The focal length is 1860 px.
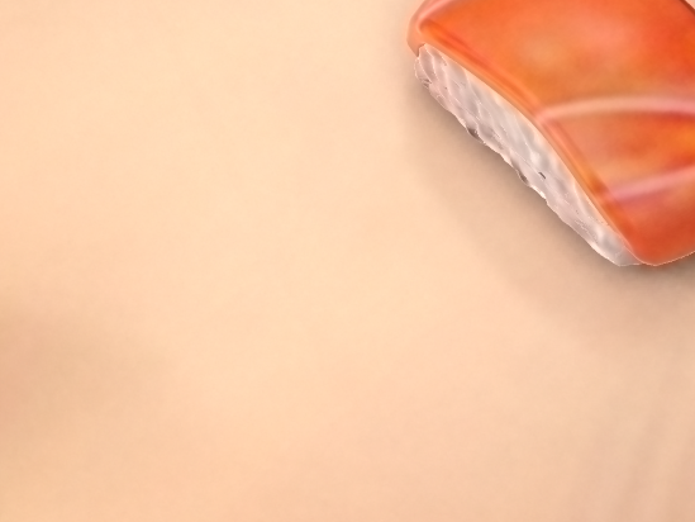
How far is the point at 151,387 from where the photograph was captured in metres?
0.27

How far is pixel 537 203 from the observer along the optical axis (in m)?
0.28

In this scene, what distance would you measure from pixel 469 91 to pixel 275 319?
0.04m

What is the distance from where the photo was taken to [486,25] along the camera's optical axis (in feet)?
0.86

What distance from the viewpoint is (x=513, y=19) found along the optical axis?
261 millimetres

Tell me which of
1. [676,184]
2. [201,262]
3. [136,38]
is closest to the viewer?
[676,184]

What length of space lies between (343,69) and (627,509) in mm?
88

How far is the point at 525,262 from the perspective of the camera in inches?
10.61

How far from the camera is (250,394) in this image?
264 mm

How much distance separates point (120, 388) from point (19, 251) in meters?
0.03

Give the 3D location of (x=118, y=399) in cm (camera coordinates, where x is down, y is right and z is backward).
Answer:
(2.0, -3.3, -26.6)

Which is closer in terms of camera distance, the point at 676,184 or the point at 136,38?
the point at 676,184

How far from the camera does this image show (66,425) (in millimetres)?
265

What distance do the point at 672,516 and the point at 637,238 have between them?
0.125ft

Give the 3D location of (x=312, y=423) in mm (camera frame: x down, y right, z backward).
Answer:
(23, -5, -260)

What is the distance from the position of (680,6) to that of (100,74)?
9.5 centimetres

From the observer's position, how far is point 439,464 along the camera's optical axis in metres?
0.25

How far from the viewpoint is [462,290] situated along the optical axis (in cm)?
26.8

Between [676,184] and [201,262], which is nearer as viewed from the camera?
[676,184]

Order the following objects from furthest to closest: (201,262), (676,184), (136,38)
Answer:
(136,38), (201,262), (676,184)

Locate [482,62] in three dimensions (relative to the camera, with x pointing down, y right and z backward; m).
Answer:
(-0.028, 0.019, -0.260)

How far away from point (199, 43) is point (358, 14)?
0.085ft
